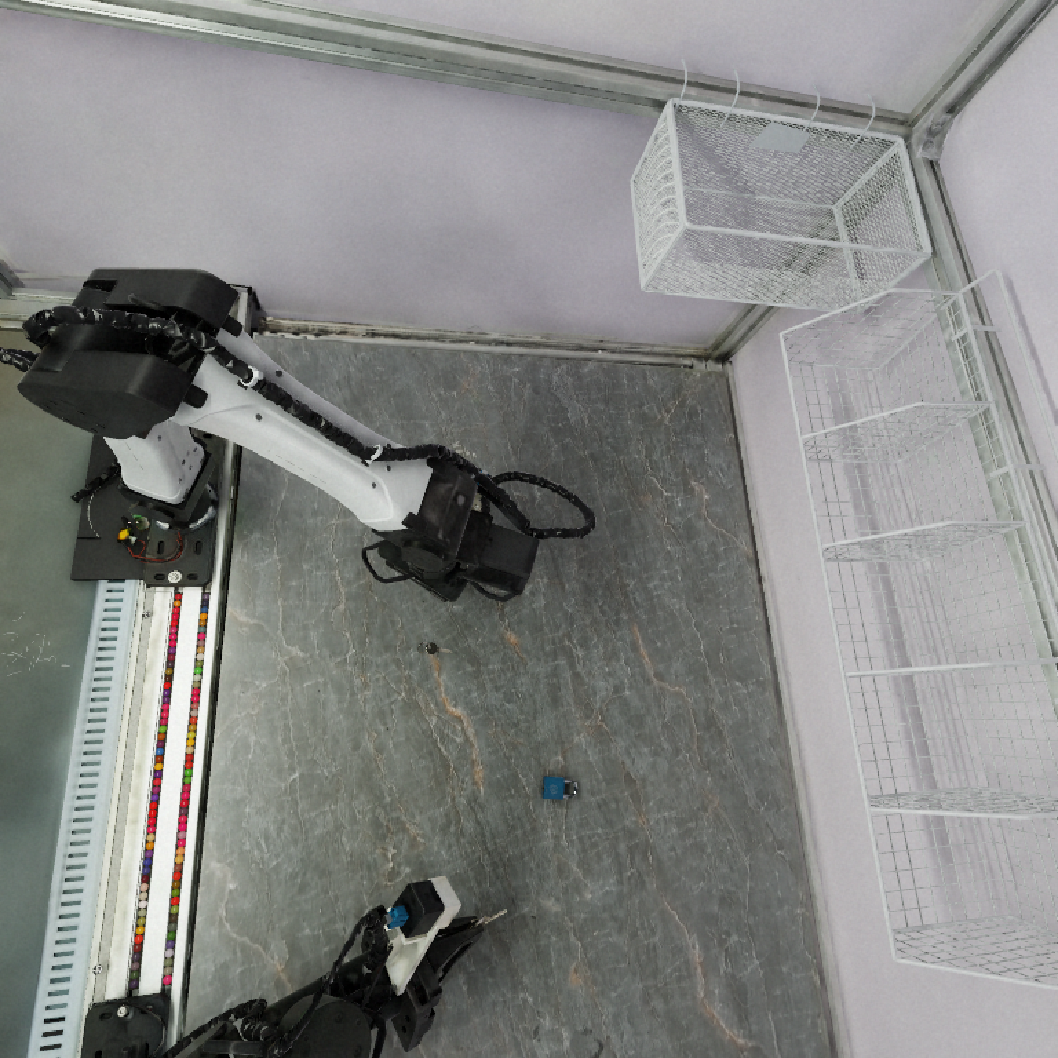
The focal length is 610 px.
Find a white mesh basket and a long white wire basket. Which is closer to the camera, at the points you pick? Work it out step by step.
White mesh basket: pixel (794, 142), depth ≈ 62.1 cm
Long white wire basket: pixel (1051, 605), depth ≈ 48.5 cm
Compare the depths: 48.5 < 62.1
Answer: long white wire basket
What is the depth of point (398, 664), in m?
0.744
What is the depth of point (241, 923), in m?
0.637
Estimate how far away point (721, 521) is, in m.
0.895
